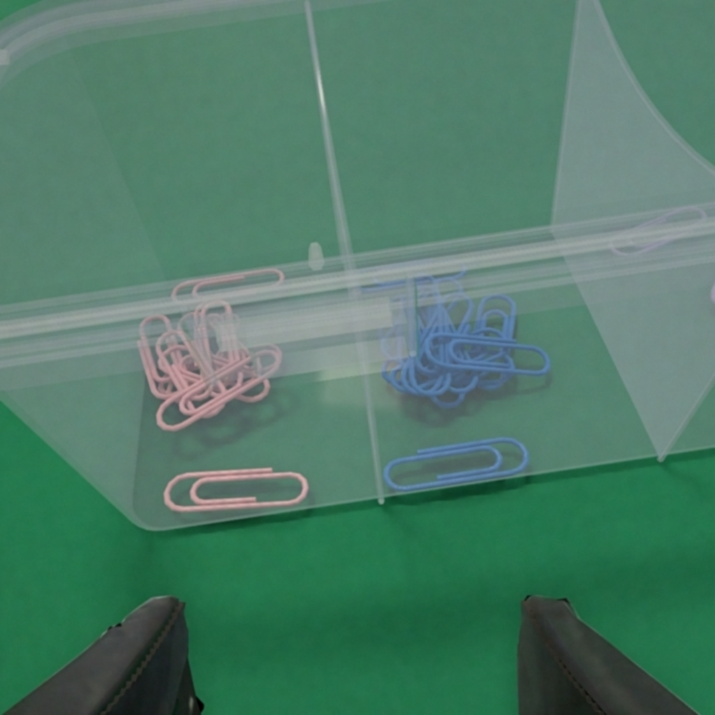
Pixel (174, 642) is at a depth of 3 in.
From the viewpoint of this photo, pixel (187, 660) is 3 in away.
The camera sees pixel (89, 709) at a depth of 2 in.
